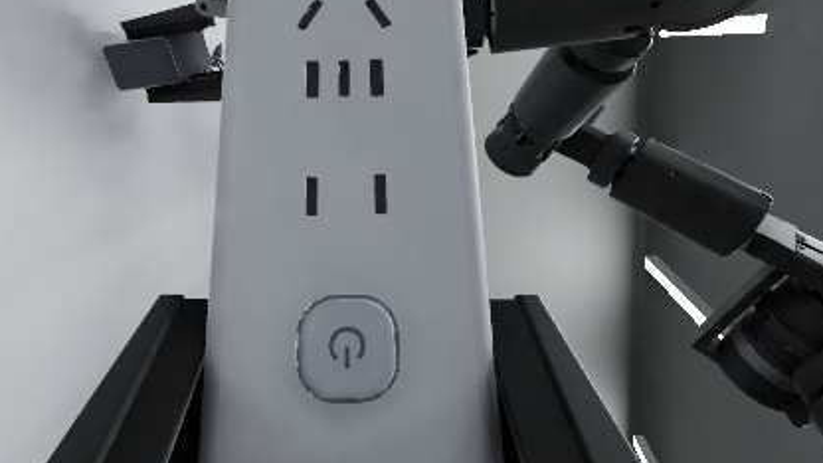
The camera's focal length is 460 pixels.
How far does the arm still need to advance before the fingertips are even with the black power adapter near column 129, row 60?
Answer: 23.5 centimetres
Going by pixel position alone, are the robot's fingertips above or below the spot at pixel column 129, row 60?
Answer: below
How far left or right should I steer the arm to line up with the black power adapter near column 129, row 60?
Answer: 14.9 centimetres left
